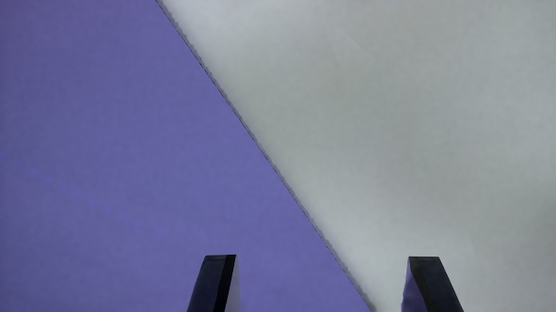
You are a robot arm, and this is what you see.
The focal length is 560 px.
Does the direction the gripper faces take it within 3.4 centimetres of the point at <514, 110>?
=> no
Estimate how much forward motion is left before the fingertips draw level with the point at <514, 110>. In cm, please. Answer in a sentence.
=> Measured along the approach axis, the fingertips are short of the point at <514, 110> by 11.0 centimetres.
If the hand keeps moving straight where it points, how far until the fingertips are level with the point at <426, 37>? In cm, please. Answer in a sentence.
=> The approach depth from the fingertips to the point at <426, 37> is about 9.4 centimetres.
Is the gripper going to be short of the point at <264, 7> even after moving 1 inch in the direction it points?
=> yes
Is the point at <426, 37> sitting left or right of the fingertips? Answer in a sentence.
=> To line up with the point at <426, 37>, the gripper must shift right.
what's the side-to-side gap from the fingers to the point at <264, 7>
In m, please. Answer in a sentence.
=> The left/right displacement of the point at <264, 7> relative to the tool tip is 0.016 metres left.
